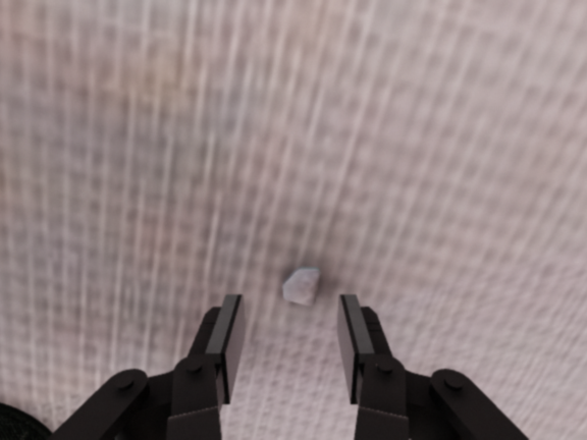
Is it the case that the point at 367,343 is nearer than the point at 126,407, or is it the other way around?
the point at 126,407

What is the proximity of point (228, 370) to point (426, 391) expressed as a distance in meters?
0.063

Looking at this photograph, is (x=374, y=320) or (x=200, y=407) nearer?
(x=200, y=407)

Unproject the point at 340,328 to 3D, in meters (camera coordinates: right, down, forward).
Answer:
(0.019, 0.046, 0.143)

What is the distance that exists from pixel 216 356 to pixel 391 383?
5.5cm

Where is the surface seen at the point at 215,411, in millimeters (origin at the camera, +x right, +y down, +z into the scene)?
(-19, 48, 87)

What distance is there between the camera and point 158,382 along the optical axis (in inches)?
4.24

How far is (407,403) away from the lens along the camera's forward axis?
0.101 meters

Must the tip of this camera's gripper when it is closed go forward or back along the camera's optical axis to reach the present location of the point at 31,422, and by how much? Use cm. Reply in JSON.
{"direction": "forward", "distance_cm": 5.1}

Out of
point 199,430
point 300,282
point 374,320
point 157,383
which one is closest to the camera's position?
point 199,430

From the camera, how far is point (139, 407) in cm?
9.8

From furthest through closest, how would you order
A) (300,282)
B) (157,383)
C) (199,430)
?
1. (300,282)
2. (157,383)
3. (199,430)

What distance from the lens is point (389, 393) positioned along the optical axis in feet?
0.319

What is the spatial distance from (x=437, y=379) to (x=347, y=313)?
0.039m

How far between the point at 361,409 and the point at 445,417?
0.087ft

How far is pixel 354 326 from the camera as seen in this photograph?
12.6 centimetres

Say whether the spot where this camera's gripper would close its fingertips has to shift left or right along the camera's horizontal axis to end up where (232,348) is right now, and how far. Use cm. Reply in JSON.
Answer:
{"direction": "left", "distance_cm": 2.1}

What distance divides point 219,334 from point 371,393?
5.4cm

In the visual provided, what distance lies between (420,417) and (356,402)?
2.6 centimetres

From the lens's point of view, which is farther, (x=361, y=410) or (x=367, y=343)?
(x=367, y=343)

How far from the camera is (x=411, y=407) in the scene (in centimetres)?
10.1

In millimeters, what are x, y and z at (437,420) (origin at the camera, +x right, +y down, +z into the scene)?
(41, 58, 99)

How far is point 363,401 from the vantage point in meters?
0.095

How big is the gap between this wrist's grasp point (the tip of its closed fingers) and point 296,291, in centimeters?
1.9

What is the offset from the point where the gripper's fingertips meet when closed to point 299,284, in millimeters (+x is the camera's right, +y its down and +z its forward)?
(4, -12, 16)

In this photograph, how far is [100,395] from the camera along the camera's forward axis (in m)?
0.097

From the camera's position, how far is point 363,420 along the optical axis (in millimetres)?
84
